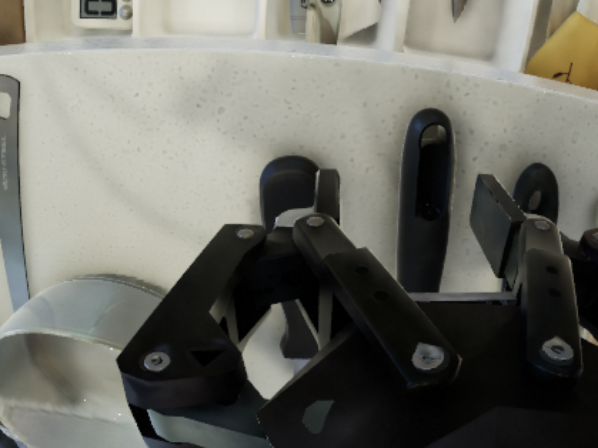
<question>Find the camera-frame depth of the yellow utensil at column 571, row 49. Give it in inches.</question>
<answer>Looks like 10.7 in.</answer>
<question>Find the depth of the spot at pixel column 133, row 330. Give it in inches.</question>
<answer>Looks like 8.7 in.</answer>
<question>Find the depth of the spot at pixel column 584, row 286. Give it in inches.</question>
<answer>Looks like 4.6 in.</answer>
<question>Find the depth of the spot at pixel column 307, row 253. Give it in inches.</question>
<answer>Looks like 4.5 in.</answer>
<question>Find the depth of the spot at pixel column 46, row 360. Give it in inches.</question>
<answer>Looks like 12.2 in.</answer>
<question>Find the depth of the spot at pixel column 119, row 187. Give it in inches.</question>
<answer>Looks like 9.4 in.</answer>
